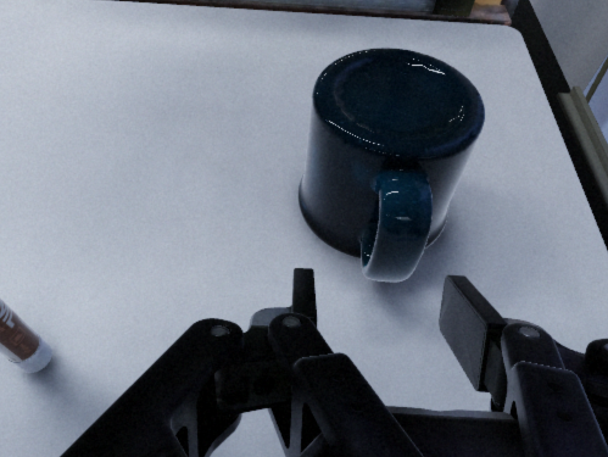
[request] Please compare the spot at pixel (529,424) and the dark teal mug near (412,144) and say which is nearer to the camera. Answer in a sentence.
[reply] The spot at pixel (529,424) is nearer the lens.
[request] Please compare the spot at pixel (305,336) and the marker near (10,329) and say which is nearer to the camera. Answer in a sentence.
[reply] The spot at pixel (305,336) is nearer the lens.
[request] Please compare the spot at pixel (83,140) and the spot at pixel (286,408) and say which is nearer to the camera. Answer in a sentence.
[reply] The spot at pixel (286,408) is nearer the lens.
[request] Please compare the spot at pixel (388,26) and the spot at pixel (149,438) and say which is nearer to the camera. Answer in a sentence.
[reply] The spot at pixel (149,438) is nearer the lens.
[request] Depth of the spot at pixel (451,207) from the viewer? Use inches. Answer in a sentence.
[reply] That's 12.8 inches.
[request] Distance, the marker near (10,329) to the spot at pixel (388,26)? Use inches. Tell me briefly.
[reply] Approximately 16.6 inches.
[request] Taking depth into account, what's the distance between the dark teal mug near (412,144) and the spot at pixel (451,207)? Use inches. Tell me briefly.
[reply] approx 4.4 inches
